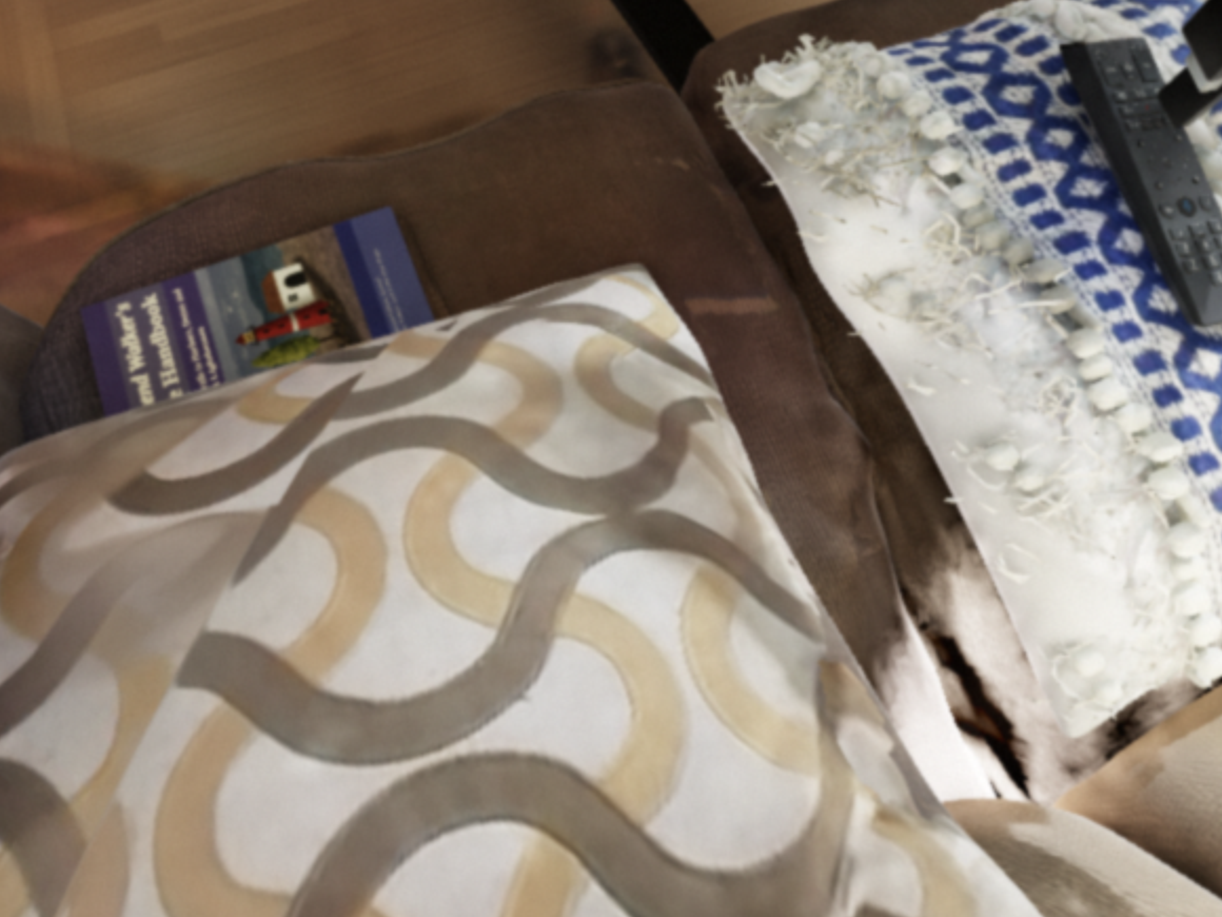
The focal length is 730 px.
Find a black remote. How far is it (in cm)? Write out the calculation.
Pixel: (1204, 241)
Endpoints: (1123, 196), (1200, 162)
Apparent span = √((1200 − 1123)² + (196 − 162)²) = 84 px
Actual span ≈ 4.7 cm
Depth = focal length × actual span ÷ apparent span = 730 × 4.7 ÷ 84 = 40.8 cm
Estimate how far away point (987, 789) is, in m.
0.437
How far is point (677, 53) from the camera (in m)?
1.112
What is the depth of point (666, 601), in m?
0.298
